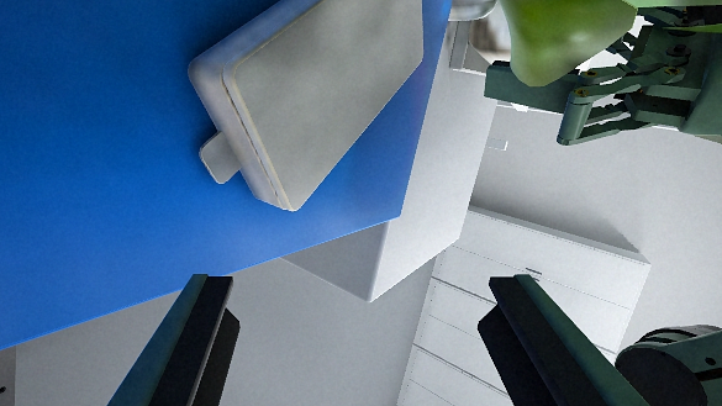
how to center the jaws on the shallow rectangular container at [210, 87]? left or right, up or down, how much Left 5.9 cm, then up 5.3 cm
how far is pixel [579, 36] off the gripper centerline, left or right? Right 6.6 cm
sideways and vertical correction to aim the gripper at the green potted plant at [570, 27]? Right 6.2 cm, then up 7.7 cm
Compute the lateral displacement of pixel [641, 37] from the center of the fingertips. Right 18.3 cm
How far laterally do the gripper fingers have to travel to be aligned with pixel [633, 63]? Right 15.9 cm
